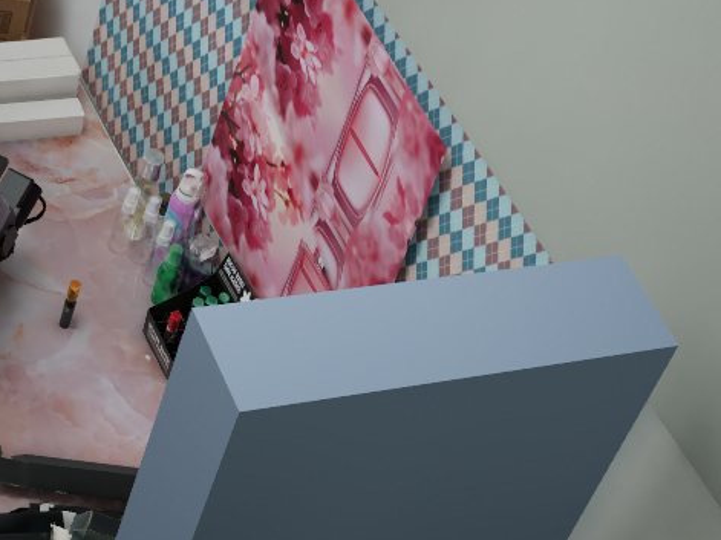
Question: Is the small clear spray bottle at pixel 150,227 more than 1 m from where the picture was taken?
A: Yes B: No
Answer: A: Yes

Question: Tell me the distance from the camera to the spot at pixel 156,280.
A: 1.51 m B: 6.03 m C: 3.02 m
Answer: C: 3.02 m

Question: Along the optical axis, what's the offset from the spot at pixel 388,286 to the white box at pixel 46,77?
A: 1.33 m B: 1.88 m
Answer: A: 1.33 m

